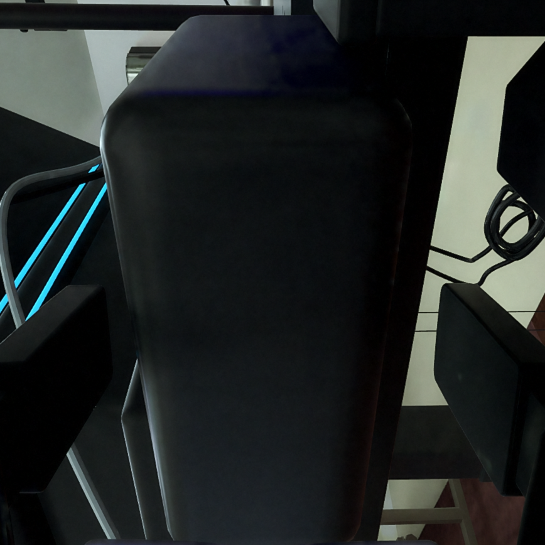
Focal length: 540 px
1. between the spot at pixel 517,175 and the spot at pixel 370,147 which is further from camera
spot at pixel 517,175
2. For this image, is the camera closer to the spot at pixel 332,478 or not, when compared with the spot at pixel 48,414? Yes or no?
No
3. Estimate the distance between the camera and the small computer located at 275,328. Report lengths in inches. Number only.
3.8
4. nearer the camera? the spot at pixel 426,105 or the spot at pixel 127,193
spot at pixel 127,193
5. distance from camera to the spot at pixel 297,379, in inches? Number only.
4.1
